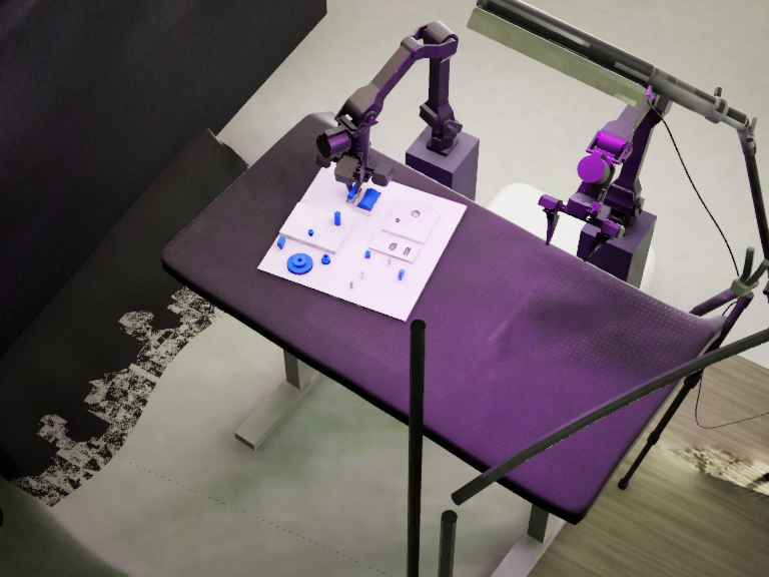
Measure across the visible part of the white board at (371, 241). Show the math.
Real size ≈ 38.1 cm
Opposite edges: (291, 212), (436, 264)
Apparent size = √((436 - 291)² + (264 - 212)²) = 154 px
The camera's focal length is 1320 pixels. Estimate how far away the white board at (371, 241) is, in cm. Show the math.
Depth = focal length · real size / apparent size = 1320 · 38.1 / 154 = 326.6 cm
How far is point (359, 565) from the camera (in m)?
3.500
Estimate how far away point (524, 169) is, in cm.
435.7
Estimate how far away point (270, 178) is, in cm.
333.5
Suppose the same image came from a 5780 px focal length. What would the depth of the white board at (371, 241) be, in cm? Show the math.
Depth = focal length · real size / apparent size = 5780 · 38.1 / 154 = 1430.0 cm
